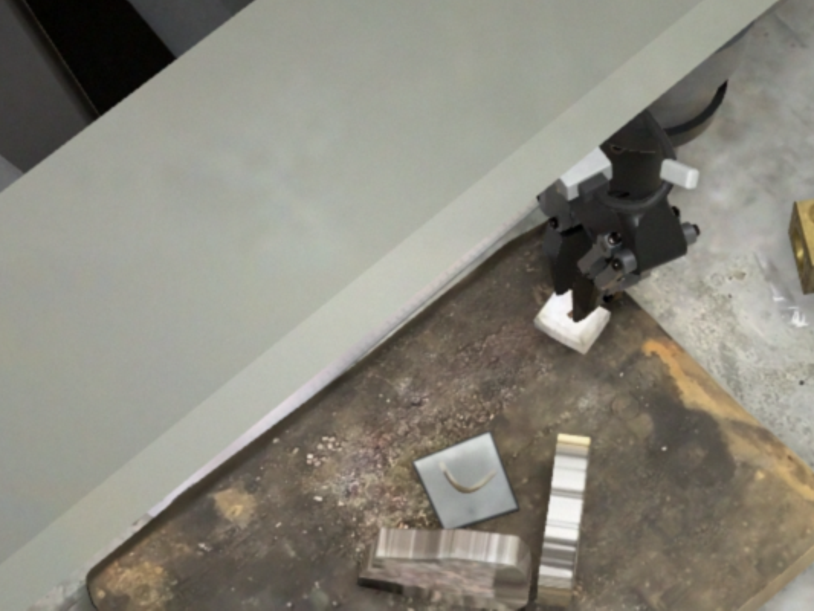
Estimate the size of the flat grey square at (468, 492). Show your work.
Physical size ≈ 4.2 cm
Endpoints: (450, 444), (480, 523)
Size in the image = sqrt((480 - 450)^2 + (523 - 444)^2) = 85 px
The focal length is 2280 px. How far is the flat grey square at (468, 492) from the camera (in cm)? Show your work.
Distance from the camera = focal length * physical size / size in the image = 2280 * 4.2 / 85 = 112.7 cm
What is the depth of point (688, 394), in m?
1.089
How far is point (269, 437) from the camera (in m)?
1.098
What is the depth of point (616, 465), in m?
1.077
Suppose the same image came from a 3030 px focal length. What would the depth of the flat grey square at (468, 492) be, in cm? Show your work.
Distance from the camera = focal length * physical size / size in the image = 3030 * 4.2 / 85 = 149.7 cm
